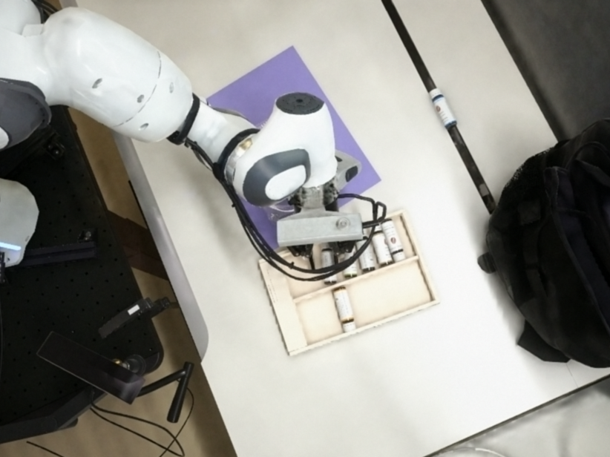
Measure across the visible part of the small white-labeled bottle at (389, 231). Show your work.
Actual span ~ 6.3 cm
Opposite edges: (385, 220), (397, 252)
Span in pixels = sqrt((397 - 385)**2 + (252 - 220)**2) = 34 px
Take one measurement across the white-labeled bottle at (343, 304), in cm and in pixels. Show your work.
Actual span ~ 6.3 cm
Opposite edges: (339, 287), (348, 322)
Span in pixels = sqrt((348 - 339)**2 + (322 - 287)**2) = 36 px
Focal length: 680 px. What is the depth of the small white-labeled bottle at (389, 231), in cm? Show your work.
Distance from the camera = focal length * actual span / span in pixels = 680 * 6.3 / 34 = 126.0 cm
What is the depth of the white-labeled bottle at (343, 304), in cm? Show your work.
Distance from the camera = focal length * actual span / span in pixels = 680 * 6.3 / 36 = 119.0 cm
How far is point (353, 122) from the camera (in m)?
1.288
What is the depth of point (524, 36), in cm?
122.3
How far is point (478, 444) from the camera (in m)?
1.166
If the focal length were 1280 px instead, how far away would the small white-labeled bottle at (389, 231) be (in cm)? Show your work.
Distance from the camera = focal length * actual span / span in pixels = 1280 * 6.3 / 34 = 237.2 cm
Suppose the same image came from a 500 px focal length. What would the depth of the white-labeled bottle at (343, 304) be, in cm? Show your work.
Distance from the camera = focal length * actual span / span in pixels = 500 * 6.3 / 36 = 87.5 cm
